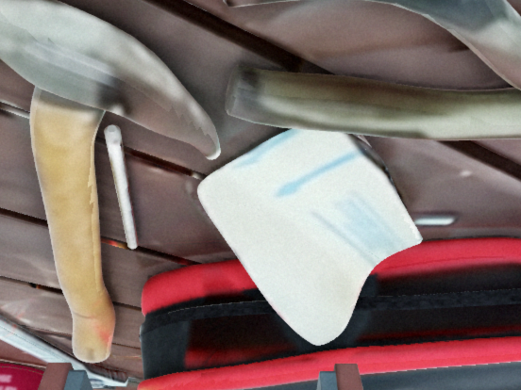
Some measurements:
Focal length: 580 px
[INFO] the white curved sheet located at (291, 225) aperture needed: 2.8 in
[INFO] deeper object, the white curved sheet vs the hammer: the white curved sheet
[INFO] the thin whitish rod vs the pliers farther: the thin whitish rod
